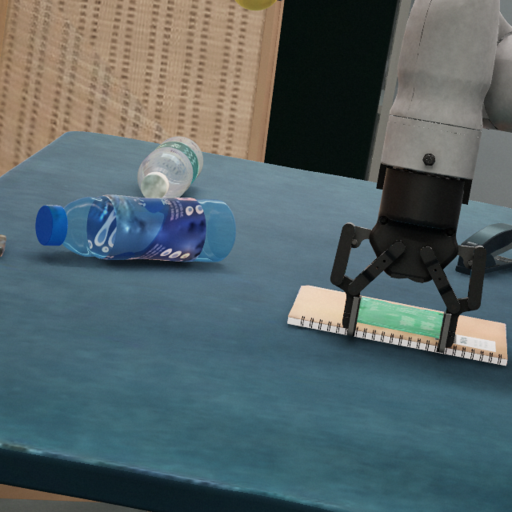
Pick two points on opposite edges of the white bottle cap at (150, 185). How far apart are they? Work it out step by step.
Real size ~ 3.4 cm
Endpoints: (140, 185), (168, 185)
Size in the image = 168 - 140 = 28 px
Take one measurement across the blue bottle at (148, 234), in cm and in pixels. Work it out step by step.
Real size ~ 6.4 cm
Endpoints: (148, 259), (150, 197)
Size in the image = sqrt((150 - 148)**2 + (259 - 197)**2) = 62 px
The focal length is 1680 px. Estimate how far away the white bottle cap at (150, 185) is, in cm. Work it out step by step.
Distance from the camera = focal length * real size / size in the image = 1680 * 3.4 / 28 = 204.0 cm
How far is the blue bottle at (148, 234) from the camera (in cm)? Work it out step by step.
Distance from the camera = focal length * real size / size in the image = 1680 * 6.4 / 62 = 173.4 cm
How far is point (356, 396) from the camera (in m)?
1.418
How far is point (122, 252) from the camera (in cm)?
172.6
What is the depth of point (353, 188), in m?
2.437
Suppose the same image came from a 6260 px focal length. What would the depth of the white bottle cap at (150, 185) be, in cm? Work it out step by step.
Distance from the camera = focal length * real size / size in the image = 6260 * 3.4 / 28 = 760.1 cm
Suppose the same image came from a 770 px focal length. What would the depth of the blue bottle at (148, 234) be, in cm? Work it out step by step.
Distance from the camera = focal length * real size / size in the image = 770 * 6.4 / 62 = 79.5 cm
